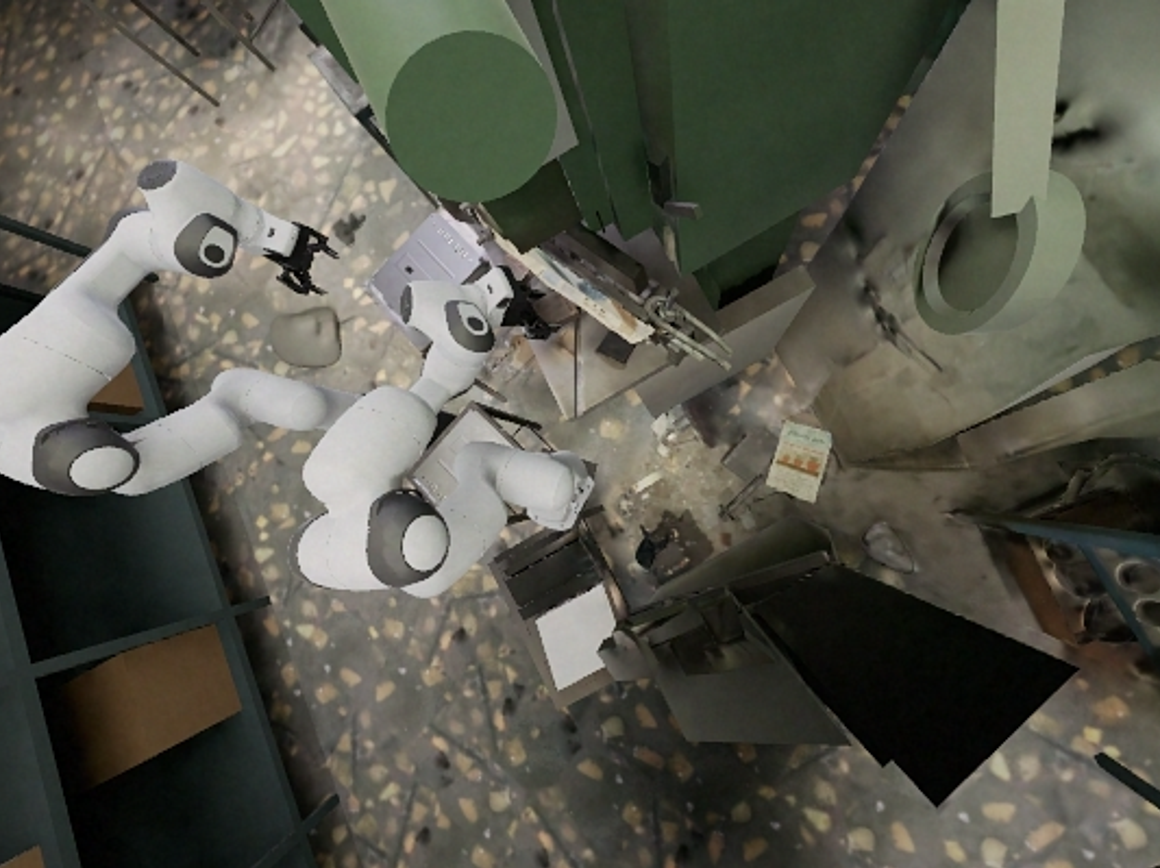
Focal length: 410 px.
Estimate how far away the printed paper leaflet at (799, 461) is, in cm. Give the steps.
Physical size: about 28.5 cm
Opposite edges: (789, 493), (811, 427)
Apparent size = sqrt((811 - 789)^2 + (493 - 427)^2) = 70 px
Depth = focal length * physical size / apparent size = 410 * 28.5 / 70 = 166.9 cm
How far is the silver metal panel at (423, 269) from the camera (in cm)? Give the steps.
Physical size: about 30.1 cm
Opposite edges: (389, 304), (459, 235)
Apparent size = sqrt((459 - 389)^2 + (304 - 235)^2) = 98 px
Depth = focal length * physical size / apparent size = 410 * 30.1 / 98 = 125.9 cm
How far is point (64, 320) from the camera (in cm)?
60.1
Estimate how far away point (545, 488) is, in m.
0.782
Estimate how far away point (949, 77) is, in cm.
67.3
